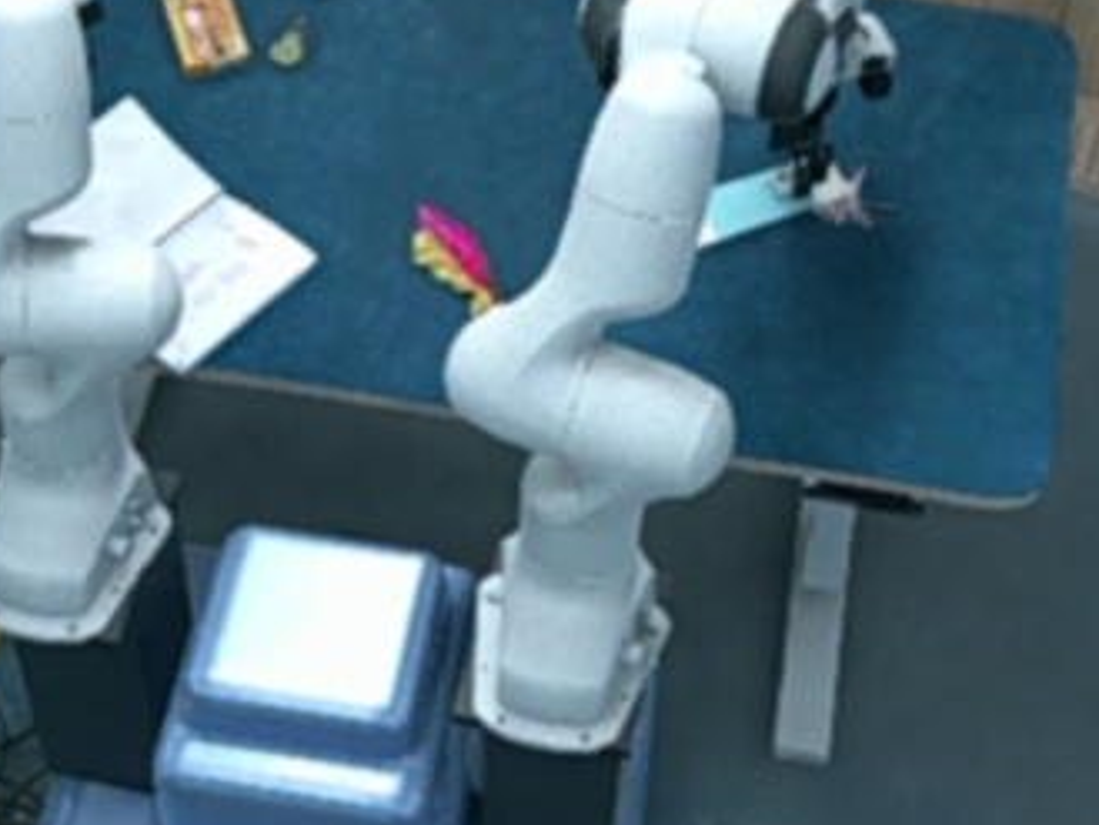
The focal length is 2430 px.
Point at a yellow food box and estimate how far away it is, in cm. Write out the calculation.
Pixel: (192, 28)
Opposite edges: (170, 33), (233, 12)
Apparent size = sqrt((233 - 170)^2 + (33 - 12)^2) = 66 px
Real size: about 7.8 cm
Distance = focal length * real size / apparent size = 2430 * 7.8 / 66 = 287.2 cm
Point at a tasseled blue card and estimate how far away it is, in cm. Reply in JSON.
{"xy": [733, 205], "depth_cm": 268.6}
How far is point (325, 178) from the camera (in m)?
2.709
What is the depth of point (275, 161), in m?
2.724
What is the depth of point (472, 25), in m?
2.865
